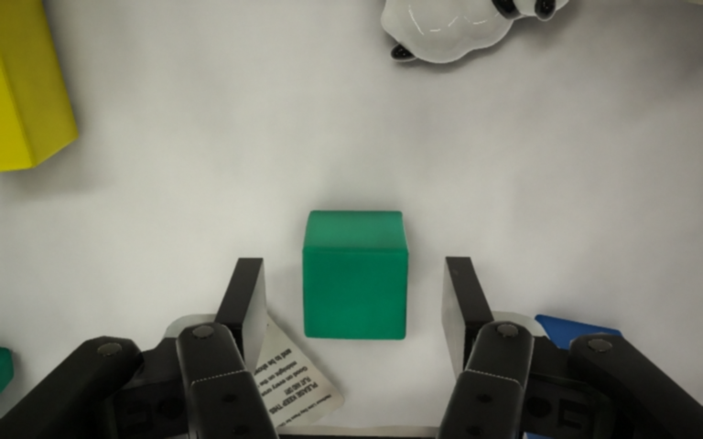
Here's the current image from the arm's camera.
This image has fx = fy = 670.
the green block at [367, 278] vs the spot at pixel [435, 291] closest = The green block at [367, 278].
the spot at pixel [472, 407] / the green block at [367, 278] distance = 7.3 cm.
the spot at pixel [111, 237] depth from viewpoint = 21.2 cm.
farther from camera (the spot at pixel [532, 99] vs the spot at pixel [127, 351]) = The spot at pixel [532, 99].
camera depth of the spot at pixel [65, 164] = 20.3 cm.
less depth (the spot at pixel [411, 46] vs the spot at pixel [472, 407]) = The spot at pixel [472, 407].
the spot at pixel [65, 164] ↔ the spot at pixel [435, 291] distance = 12.2 cm.
